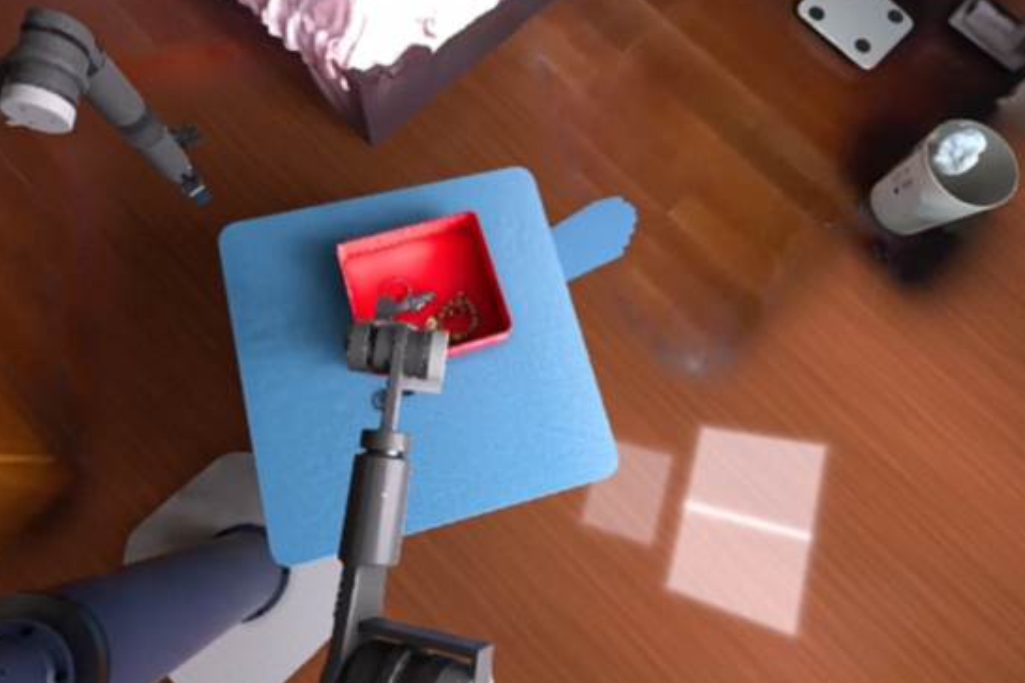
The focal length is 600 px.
Estimate the distance from the camera to the white rectangular slab. roughly 1.96 m
Am I right that the waste bin is wider than 0.6 m? Write 1 for yes and 0 for no. 0
Could you tell me how far apart the white rectangular slab at (860, 12) and the waste bin at (945, 158) really are? roughly 0.73 m
which of the red box at (457, 246) and the waste bin does the camera see from farther away the waste bin
